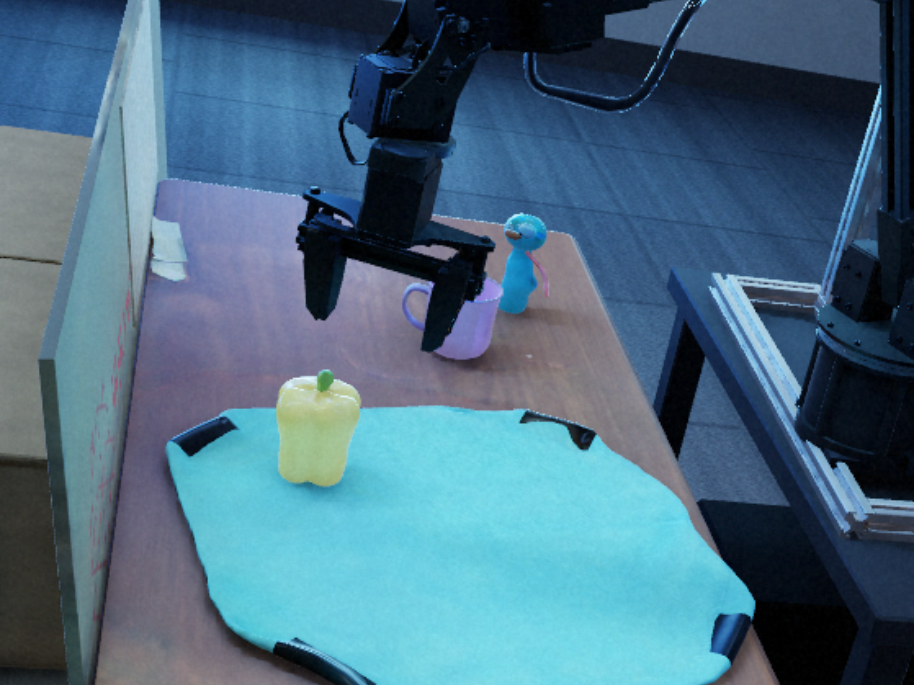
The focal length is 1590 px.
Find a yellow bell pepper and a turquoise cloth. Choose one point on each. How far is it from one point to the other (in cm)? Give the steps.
Yellow bell pepper: at (306, 440), depth ≈ 87.4 cm
Turquoise cloth: at (422, 556), depth ≈ 85.2 cm
Difference across the image ≈ 9.1 cm
Depth difference = 87.4 - 85.2 = 2.2 cm
Total distance = √(difference across the image² + depth difference²) = √(9.1² + 2.2²) = 9.4 cm
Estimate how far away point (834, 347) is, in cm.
105.8
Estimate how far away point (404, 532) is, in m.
0.870
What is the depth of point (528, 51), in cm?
78.2
